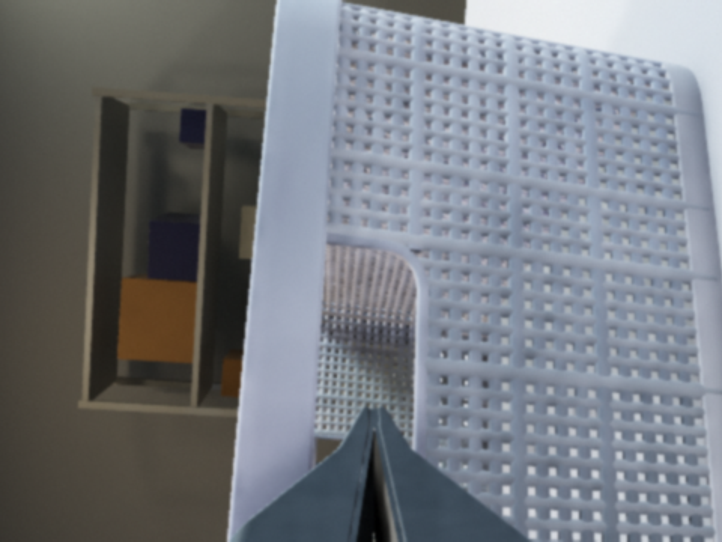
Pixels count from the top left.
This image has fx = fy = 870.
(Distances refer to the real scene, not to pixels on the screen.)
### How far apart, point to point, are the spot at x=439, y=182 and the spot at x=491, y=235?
~20 millimetres

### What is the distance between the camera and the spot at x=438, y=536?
~139 millimetres

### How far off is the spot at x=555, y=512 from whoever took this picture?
~356 millimetres

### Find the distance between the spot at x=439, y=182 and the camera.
~233 millimetres

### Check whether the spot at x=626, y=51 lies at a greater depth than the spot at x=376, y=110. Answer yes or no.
yes

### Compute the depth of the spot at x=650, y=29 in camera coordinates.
~302 millimetres

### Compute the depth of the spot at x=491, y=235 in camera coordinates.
~229 millimetres

